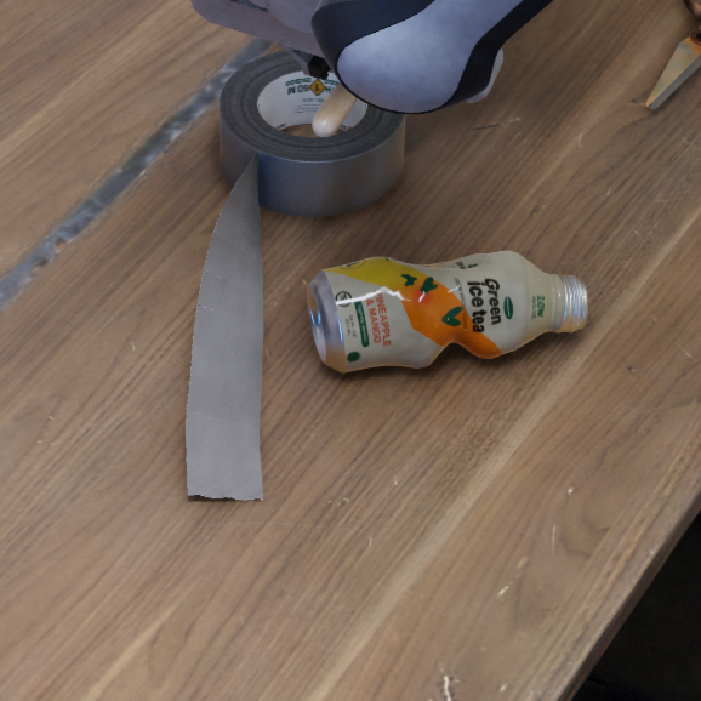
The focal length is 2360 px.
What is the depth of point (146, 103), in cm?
176.4
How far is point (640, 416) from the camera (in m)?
1.490
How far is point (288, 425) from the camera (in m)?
1.495
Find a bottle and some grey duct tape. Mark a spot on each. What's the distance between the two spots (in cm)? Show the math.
Bottle: pixel (513, 290), depth ≈ 150.1 cm
Grey duct tape: pixel (294, 184), depth ≈ 163.8 cm
Difference in the image plane ≈ 14.5 cm
Depth difference = 163.8 − 150.1 = 13.7 cm
Straight-line distance = √(difference in the image plane² + depth difference²) = √(14.5² + 13.7²) = 19.9 cm
